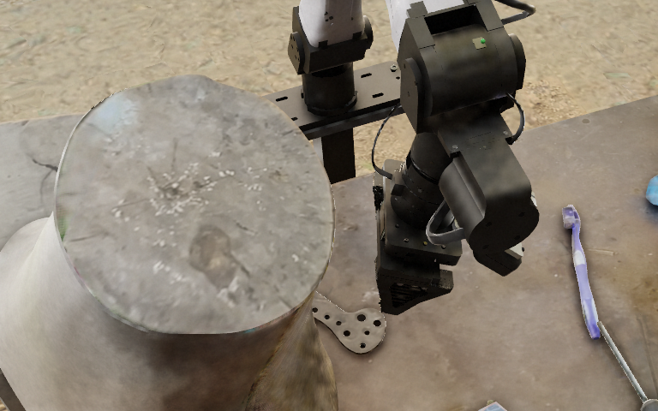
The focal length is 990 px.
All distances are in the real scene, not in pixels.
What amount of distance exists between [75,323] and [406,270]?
27.4 cm

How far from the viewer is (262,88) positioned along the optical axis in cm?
234.1

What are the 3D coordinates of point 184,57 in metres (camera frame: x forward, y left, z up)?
(2.424, 0.353, 0.362)

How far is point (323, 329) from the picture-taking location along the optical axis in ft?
3.266

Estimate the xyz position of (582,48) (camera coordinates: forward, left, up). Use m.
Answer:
(2.395, -0.612, 0.380)

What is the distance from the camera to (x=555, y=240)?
3.457 feet

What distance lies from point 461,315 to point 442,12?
378mm

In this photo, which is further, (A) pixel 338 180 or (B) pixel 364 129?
(B) pixel 364 129

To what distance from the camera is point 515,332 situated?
97.8 cm

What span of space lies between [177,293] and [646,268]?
572 millimetres

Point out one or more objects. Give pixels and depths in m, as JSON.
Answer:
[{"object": "purple toothbrush", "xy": [591, 316], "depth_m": 0.971}, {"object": "flat metal multi hole plate", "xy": [373, 340], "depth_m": 0.978}]

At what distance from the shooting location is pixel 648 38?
241.3 cm

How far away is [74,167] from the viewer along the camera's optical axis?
0.675 metres

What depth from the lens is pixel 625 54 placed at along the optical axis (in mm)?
2377

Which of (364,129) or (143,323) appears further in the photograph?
(364,129)

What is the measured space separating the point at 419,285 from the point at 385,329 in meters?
0.176

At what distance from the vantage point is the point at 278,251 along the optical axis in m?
0.668

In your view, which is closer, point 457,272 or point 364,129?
point 457,272
